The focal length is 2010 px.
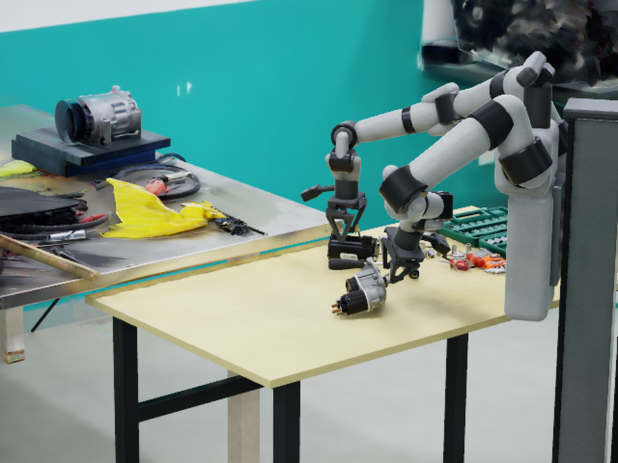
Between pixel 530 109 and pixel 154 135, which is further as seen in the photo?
pixel 154 135

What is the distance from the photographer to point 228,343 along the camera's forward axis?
425.4 cm

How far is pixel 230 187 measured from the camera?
522.1 cm

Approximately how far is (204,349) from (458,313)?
60.5 cm

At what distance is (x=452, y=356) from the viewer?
5.29 metres

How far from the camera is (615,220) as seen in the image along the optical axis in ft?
13.77

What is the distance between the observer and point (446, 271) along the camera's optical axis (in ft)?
15.55

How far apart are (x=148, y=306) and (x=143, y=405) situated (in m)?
0.30

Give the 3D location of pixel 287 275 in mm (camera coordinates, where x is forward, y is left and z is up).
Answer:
(4702, 51, -103)

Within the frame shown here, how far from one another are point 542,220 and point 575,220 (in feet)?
0.24

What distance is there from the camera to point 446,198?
14.048 feet

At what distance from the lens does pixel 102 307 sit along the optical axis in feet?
14.76

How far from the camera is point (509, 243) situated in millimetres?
4234

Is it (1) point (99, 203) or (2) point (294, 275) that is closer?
(2) point (294, 275)

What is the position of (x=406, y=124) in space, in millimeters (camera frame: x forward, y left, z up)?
(4639, -224, 247)

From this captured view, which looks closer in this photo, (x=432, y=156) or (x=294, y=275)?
(x=432, y=156)

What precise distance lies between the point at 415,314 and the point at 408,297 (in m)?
0.12

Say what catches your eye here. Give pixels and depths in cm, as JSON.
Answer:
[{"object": "yellow cloth", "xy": [143, 208], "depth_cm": 492.2}, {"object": "electrode holder", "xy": [159, 182], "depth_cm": 511.9}, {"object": "dark rectangular slab", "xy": [45, 148], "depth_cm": 533.7}, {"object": "grey cast housing", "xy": [368, 279], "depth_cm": 446.4}, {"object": "starter drive housing", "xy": [350, 307], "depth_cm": 440.2}, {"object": "compressor", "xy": [79, 124], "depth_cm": 528.4}]
